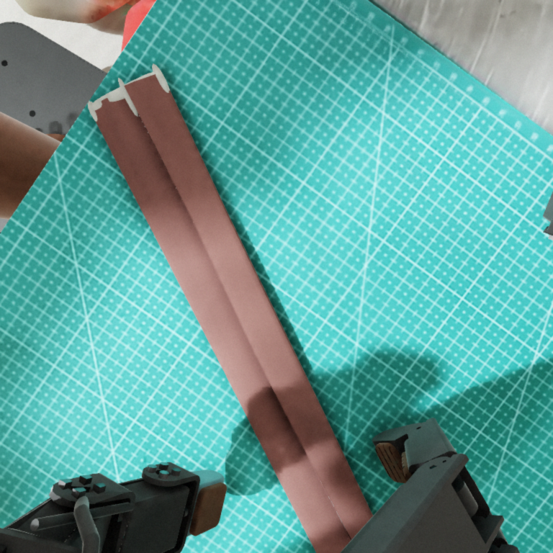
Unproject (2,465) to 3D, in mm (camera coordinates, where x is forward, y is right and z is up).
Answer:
(198, -142, -98)

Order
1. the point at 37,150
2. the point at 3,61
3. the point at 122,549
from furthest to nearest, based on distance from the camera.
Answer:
the point at 3,61, the point at 37,150, the point at 122,549

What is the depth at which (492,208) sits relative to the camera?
188 mm

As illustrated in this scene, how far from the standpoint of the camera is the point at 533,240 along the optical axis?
188 mm

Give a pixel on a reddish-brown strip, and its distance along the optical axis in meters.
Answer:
(165, 157), 0.179 meters

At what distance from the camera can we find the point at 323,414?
0.190 metres

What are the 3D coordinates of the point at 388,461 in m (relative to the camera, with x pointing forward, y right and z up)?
(0.171, 0.050, -0.083)

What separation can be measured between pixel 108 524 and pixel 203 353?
0.081 meters

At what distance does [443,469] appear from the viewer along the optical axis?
4.43 inches

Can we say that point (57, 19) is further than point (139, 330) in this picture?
Yes

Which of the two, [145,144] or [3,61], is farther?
[3,61]

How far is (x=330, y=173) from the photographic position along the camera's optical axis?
187 mm

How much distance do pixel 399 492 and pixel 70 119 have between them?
33.53 inches

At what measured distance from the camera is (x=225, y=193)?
188 millimetres

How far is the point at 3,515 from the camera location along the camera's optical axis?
0.200 meters

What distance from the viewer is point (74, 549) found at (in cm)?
10.1

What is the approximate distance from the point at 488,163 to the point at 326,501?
18.6cm

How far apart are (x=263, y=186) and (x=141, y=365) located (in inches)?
4.31
